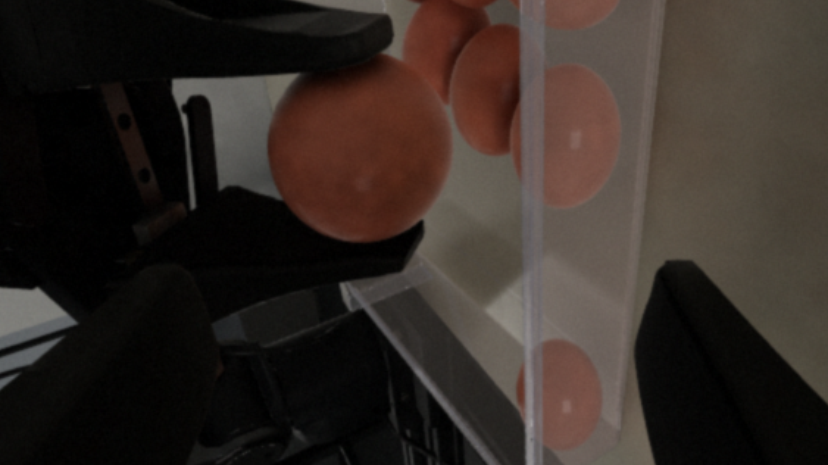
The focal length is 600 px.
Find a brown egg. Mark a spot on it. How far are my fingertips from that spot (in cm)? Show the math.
Where the fingertips would meet: pixel (424, 308), depth ≈ 9.0 cm
Brown egg: pixel (347, 159), depth ≈ 11.4 cm
Forward = object depth − fingertip depth = 11.4 − 9.0 = 2.4 cm
Right of the fingertips ≈ -1.7 cm
Down from the fingertips ≈ -2.5 cm
Straight-line distance = √(forward² + right² + down²) = √(2.4² + (-1.7)² + (-2.5)²) = 3.9 cm
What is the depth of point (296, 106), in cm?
12.1
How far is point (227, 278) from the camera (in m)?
0.14
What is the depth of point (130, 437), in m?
0.07
